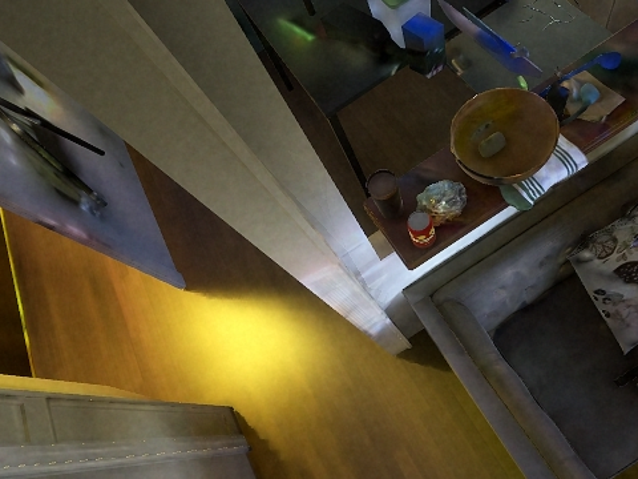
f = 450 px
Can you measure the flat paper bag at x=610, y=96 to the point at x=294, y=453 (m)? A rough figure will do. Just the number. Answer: 2.0
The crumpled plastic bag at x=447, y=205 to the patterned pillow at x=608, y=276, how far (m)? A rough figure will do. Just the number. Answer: 0.7
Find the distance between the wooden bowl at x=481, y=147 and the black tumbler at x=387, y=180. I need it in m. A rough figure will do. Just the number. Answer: 0.3
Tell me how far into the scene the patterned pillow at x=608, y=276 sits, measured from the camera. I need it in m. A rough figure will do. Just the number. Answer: 1.4
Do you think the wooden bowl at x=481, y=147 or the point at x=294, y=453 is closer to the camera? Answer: wooden bowl at x=481, y=147
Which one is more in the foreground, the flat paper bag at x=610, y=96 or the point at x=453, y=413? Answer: flat paper bag at x=610, y=96
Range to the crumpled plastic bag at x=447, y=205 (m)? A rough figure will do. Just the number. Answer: 1.2
